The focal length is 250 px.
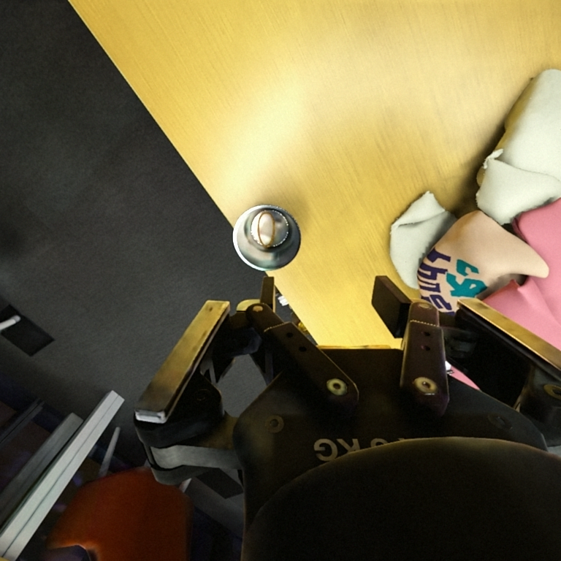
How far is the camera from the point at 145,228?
1102 mm

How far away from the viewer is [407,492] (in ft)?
0.114

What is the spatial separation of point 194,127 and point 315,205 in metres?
0.170

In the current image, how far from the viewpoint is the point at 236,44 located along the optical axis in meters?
0.262

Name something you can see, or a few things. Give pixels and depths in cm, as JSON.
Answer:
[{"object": "steel cup", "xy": [255, 250], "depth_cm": 33.8}]

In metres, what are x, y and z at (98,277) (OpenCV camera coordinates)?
(-0.867, -0.016, 1.211)

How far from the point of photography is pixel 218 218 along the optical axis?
1075mm

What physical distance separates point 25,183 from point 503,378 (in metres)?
1.524

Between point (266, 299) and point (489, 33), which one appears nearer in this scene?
point (266, 299)

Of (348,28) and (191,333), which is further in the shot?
(348,28)

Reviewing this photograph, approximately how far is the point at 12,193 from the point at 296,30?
1.384 meters

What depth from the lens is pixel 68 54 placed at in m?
0.849

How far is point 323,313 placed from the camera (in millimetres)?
402

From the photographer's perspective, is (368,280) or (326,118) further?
(368,280)

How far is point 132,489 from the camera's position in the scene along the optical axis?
3.968 feet

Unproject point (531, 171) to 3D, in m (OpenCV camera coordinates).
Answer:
(0.246, -0.107, 0.249)

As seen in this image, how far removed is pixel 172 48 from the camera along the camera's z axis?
0.265 meters

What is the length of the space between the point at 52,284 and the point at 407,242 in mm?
1565
